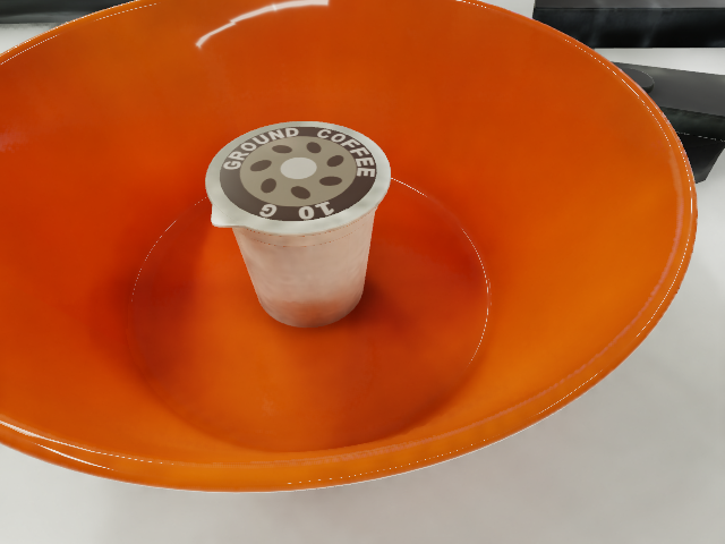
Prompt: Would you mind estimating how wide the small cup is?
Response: Something like 43 millimetres.

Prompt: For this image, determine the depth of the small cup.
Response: It's roughly 112 millimetres from the lens.

